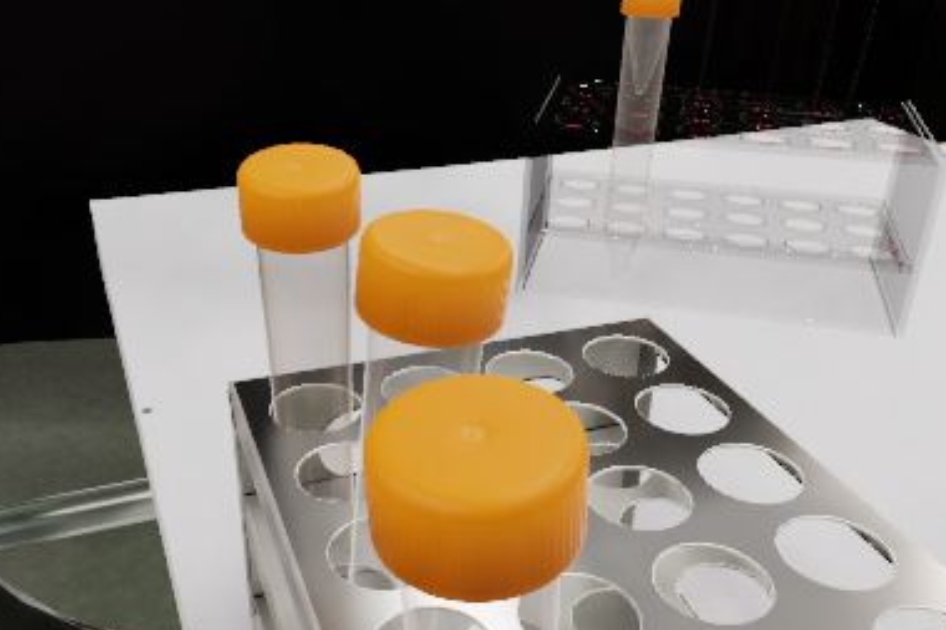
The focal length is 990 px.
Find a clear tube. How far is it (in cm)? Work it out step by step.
Position in the image: (643, 80)
Endpoints: (636, 129), (649, 17)
Size in pixels = √((649 − 636)² + (129 − 17)²) = 113 px
Actual size ≈ 4.1 cm
Depth = focal length × actual size / size in pixels = 990 × 4.1 / 113 = 35.9 cm
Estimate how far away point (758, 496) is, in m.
0.30
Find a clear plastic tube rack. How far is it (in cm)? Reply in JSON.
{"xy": [733, 275], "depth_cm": 43.0}
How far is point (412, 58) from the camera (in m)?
1.27
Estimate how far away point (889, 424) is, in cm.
33.8
